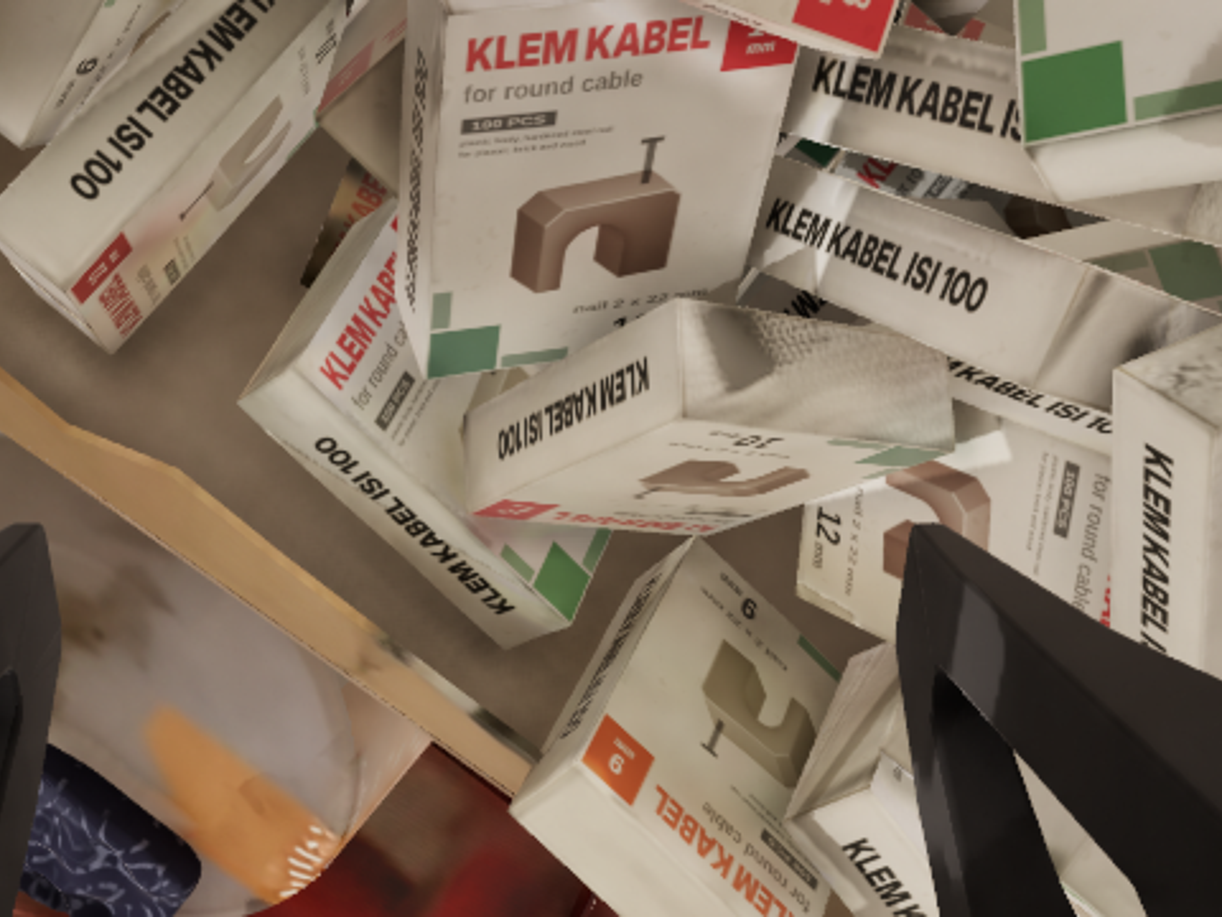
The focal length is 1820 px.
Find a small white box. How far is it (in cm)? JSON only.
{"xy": [627, 457], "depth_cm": 36.0}
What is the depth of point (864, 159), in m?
0.48
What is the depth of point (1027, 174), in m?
0.31
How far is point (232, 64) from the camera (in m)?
0.39
